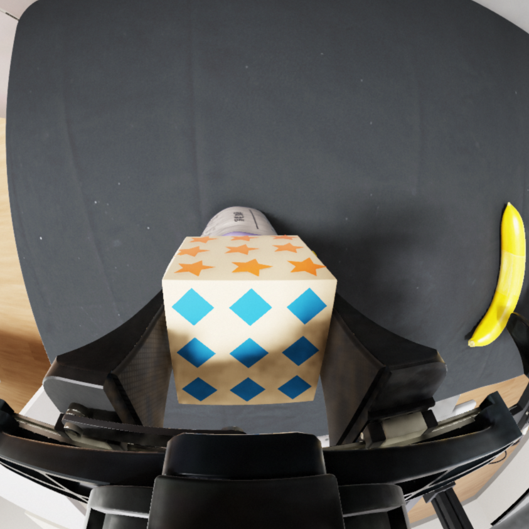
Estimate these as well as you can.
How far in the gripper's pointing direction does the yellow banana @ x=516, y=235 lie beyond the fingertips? 0.102 meters
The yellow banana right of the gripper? yep
